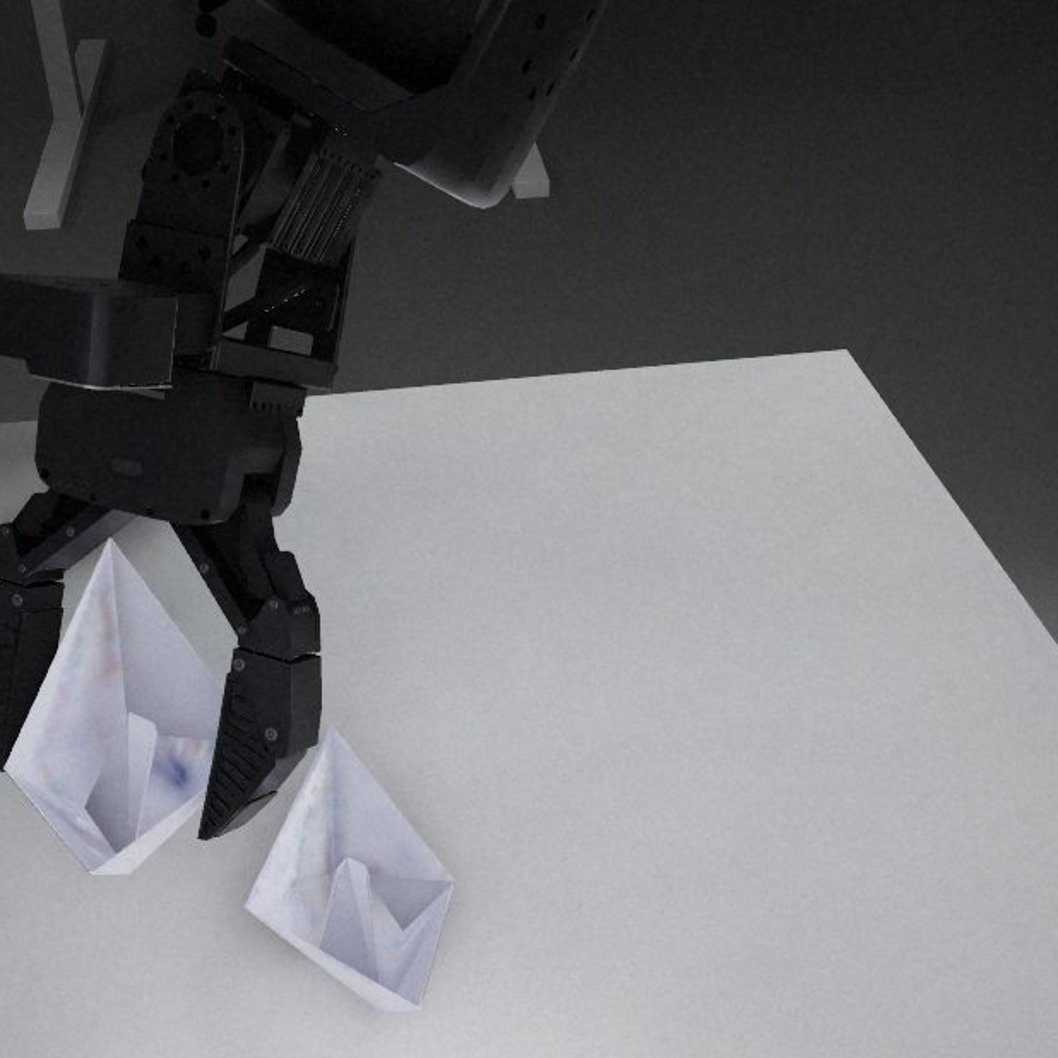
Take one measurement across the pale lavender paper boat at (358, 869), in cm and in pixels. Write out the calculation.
Real size ~ 7.9 cm
Edges: (280, 832), (446, 911)
Size in the image = sqrt((446 - 280)**2 + (911 - 832)**2) = 184 px
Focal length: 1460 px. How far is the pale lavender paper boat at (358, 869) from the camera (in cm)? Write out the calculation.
Depth = focal length * real size / size in the image = 1460 * 7.9 / 184 = 62.7 cm
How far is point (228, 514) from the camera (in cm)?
52.1
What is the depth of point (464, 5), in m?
0.468
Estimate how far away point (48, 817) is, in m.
0.537
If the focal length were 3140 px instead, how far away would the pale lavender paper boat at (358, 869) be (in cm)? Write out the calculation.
Depth = focal length * real size / size in the image = 3140 * 7.9 / 184 = 134.8 cm
